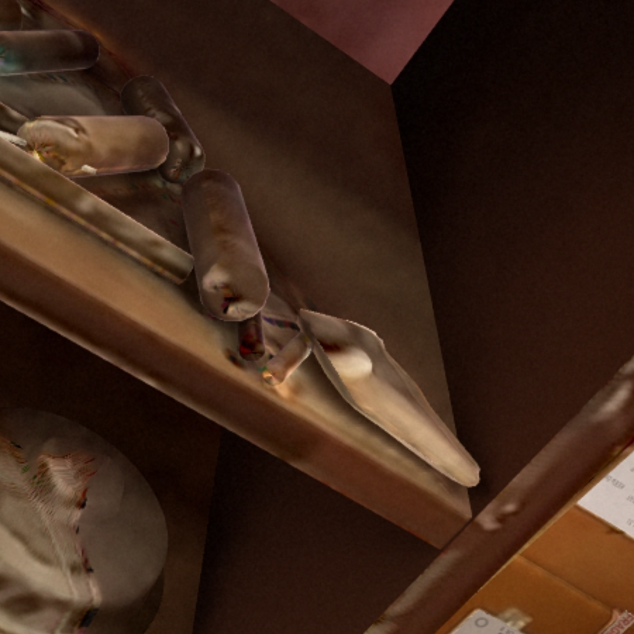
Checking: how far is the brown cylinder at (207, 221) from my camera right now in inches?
16.1 inches.
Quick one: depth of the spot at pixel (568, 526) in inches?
29.5 inches.
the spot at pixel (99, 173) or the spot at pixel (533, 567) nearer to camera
The spot at pixel (99, 173).
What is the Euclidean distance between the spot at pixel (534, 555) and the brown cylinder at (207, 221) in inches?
17.8 inches.
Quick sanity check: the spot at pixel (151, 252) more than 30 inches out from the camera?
No.
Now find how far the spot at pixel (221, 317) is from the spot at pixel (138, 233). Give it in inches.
1.7 inches.
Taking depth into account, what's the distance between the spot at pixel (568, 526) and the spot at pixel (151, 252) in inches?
18.1 inches.
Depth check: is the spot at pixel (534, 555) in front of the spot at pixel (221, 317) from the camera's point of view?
No.
